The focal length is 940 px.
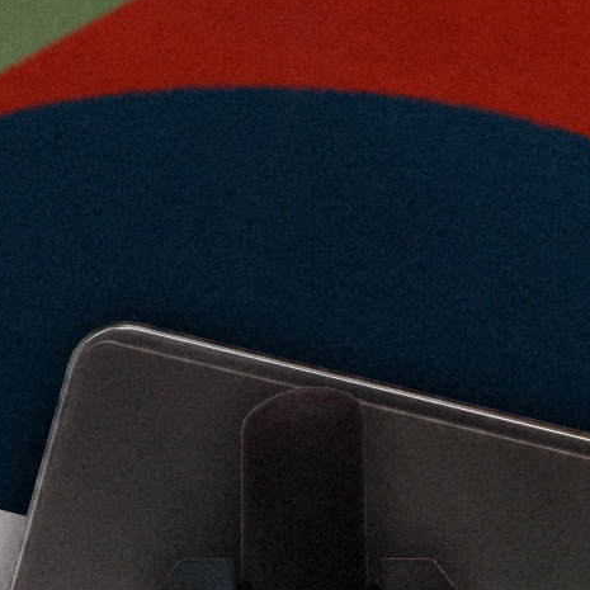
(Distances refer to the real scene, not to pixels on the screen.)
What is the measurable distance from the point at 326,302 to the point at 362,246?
11 mm

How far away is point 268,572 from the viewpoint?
4.38 inches

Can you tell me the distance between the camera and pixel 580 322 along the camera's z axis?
157 millimetres

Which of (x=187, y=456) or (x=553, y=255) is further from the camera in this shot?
(x=553, y=255)

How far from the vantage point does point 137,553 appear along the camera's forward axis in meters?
0.13

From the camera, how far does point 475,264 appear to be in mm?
158

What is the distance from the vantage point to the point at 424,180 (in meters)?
0.16

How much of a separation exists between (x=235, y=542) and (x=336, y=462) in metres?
0.03

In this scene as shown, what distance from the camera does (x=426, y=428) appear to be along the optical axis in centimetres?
13.6

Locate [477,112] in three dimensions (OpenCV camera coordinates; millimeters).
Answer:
(31, -31, 162)

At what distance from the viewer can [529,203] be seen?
160mm

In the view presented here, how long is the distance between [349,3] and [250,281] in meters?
0.05

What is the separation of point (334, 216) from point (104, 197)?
0.04 m

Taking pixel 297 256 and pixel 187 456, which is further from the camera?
pixel 297 256

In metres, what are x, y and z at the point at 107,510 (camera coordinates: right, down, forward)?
(-0.027, 0.031, 0.134)

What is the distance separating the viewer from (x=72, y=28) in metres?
0.16

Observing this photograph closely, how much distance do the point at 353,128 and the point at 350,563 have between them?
0.257ft

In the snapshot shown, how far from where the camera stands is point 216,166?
16.0 centimetres

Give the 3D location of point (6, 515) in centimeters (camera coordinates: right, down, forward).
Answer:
(-4.6, 3.6, 15.0)

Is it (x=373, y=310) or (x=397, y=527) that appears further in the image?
(x=373, y=310)

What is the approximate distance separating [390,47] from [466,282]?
0.04 meters
